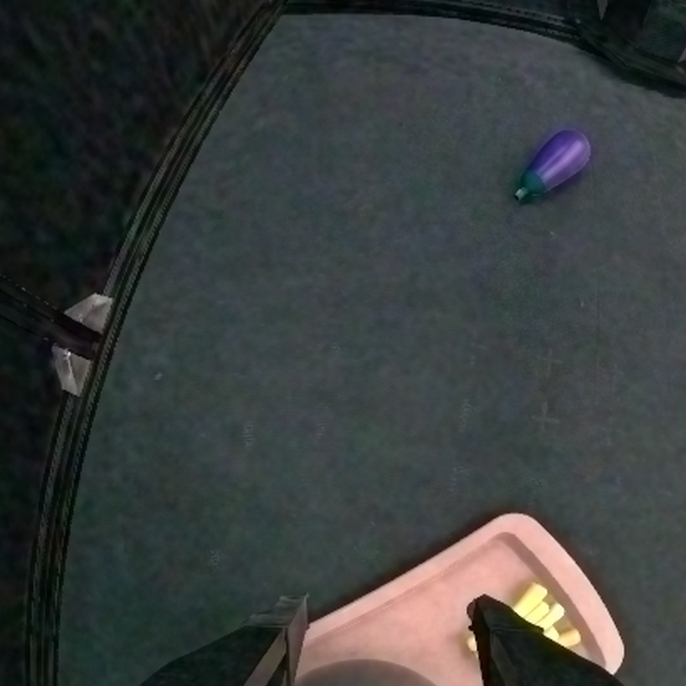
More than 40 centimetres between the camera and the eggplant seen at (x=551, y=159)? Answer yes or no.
No
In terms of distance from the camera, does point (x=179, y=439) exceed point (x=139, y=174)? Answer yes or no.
No
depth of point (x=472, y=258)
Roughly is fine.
30 centimetres
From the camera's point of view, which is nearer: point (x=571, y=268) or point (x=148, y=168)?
Point (x=571, y=268)
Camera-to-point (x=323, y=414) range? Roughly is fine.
28 centimetres
